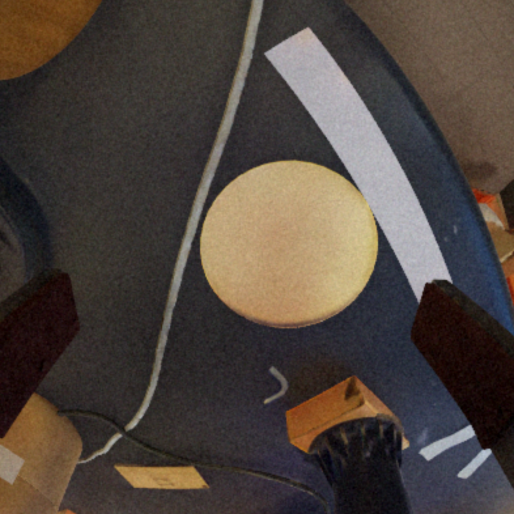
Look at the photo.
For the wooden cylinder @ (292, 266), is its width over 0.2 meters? No.
